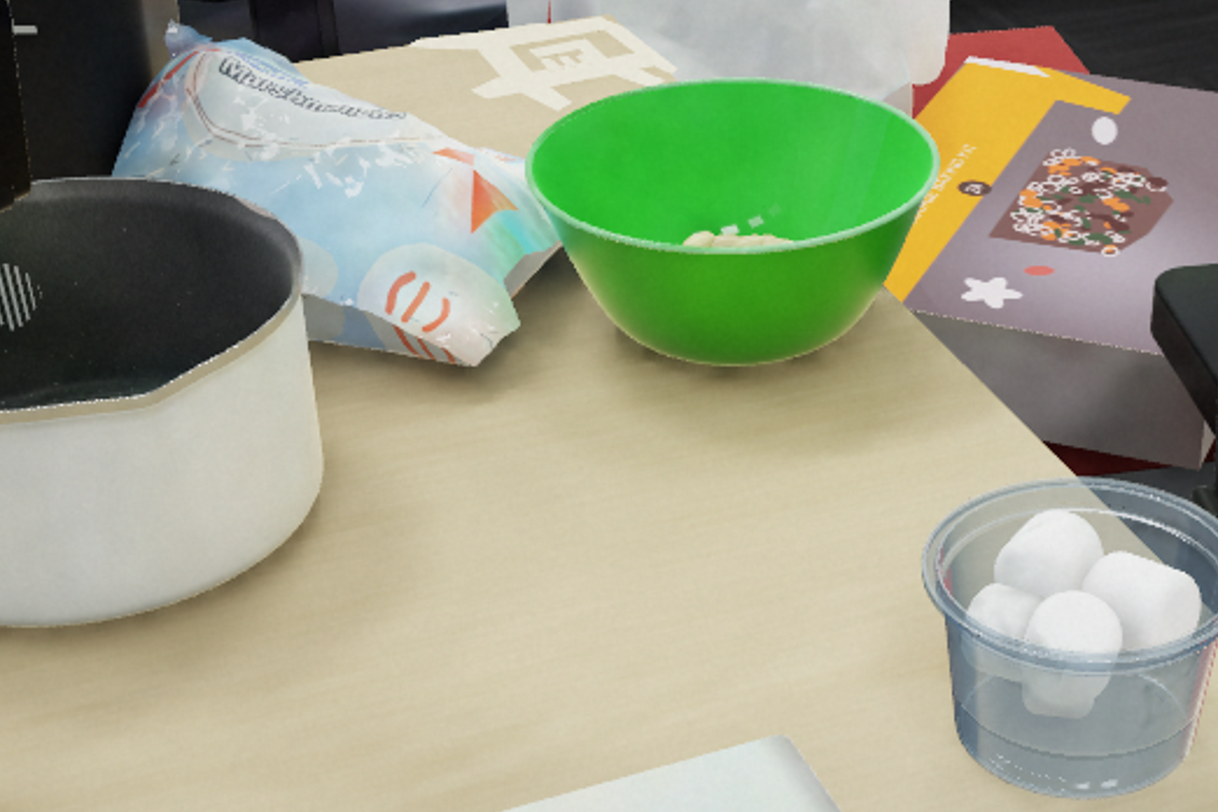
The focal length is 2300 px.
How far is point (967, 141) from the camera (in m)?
1.391
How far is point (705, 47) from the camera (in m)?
1.308
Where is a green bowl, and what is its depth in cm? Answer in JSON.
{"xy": [698, 136], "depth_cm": 94.5}
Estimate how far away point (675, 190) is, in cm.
94.6
